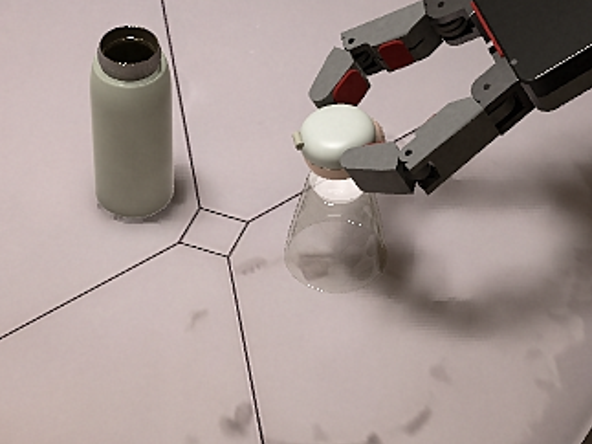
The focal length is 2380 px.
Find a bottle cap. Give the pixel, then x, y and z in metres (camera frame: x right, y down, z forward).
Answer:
(327,122), at (0.024, -0.077, 1.840)

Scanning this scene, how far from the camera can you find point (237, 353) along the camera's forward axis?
1.868 m

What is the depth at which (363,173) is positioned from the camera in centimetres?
180.5

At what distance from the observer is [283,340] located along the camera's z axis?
1879 mm

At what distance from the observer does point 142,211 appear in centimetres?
196.2

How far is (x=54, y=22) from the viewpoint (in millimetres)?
2144

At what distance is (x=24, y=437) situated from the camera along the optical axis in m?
1.804

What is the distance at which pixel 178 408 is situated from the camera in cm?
182.7

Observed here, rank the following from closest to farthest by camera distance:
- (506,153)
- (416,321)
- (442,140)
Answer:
1. (442,140)
2. (416,321)
3. (506,153)

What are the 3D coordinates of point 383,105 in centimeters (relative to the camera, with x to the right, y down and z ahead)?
(7.7, -10.2, 207.6)

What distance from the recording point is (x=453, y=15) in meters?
1.848

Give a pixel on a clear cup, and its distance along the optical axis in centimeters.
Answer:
(341, 243), 188.5 centimeters

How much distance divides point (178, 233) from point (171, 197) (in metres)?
0.038

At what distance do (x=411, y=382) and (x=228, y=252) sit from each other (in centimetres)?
20.0

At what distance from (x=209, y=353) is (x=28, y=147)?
0.281 metres

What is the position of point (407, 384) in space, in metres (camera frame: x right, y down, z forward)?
(0.087, 0.126, 1.849)

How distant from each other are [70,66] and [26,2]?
0.322 ft

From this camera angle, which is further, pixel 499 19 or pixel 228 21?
pixel 228 21

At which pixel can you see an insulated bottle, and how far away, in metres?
(127, 52), 1.915 metres

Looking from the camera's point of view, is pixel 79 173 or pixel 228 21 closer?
pixel 79 173
